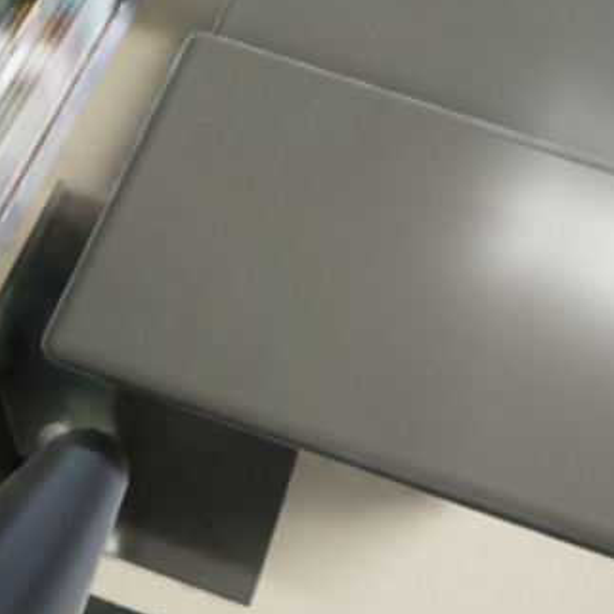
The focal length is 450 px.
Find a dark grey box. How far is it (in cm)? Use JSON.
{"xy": [536, 259], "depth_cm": 12.9}
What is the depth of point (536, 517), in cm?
11.1
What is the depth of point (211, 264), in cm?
12.3
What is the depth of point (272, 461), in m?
0.205
